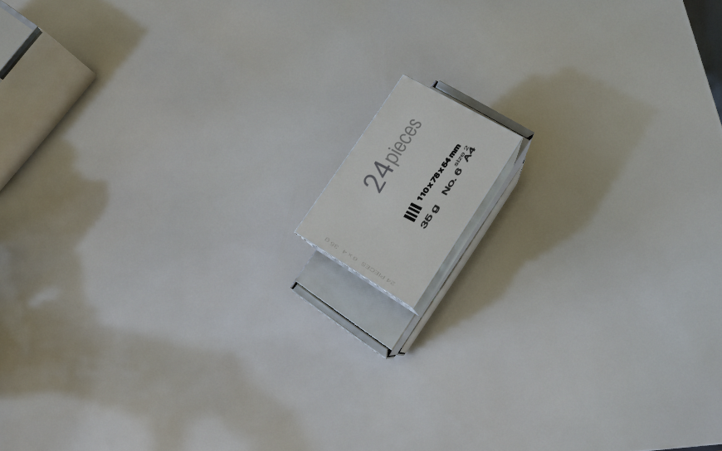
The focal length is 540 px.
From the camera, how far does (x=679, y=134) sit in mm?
429

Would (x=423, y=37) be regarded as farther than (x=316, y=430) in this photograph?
Yes

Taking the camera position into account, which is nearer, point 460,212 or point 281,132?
point 460,212

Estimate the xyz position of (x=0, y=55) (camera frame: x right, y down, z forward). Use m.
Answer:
(-0.303, -0.143, 0.457)

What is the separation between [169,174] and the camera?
494 mm

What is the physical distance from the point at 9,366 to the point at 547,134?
50.1cm

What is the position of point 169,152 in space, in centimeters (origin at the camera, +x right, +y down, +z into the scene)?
(-17.6, -6.7, 49.9)

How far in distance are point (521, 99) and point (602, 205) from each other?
0.11 meters

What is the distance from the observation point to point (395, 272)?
28.0cm

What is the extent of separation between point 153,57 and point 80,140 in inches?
4.16

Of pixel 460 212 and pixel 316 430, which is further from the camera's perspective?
pixel 316 430

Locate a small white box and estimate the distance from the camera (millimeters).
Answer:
(368, 204), 291 millimeters

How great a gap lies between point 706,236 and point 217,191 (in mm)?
405

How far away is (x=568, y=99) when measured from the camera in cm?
45.1

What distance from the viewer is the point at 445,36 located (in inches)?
19.04

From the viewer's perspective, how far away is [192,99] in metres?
0.51

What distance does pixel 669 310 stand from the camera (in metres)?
0.40

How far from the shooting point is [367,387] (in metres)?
0.42
